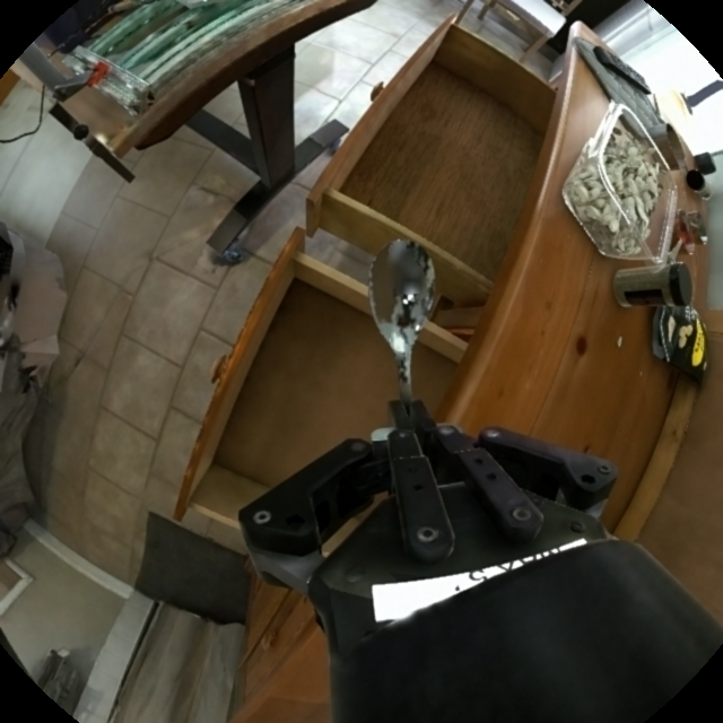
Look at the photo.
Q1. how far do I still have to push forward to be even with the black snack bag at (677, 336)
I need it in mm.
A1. about 102 mm

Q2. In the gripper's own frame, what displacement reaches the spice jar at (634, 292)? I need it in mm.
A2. 273 mm to the right, 80 mm up, 86 mm forward

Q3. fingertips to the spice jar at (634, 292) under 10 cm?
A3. nope

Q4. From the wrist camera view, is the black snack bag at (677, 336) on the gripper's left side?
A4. nope

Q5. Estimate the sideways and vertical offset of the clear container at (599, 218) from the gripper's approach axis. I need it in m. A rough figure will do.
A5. 0.21 m to the right, 0.15 m up

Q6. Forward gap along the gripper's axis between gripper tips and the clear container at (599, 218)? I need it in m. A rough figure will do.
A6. about 0.09 m

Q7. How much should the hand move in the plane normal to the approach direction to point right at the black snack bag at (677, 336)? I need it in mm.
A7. 418 mm to the right, 33 mm up

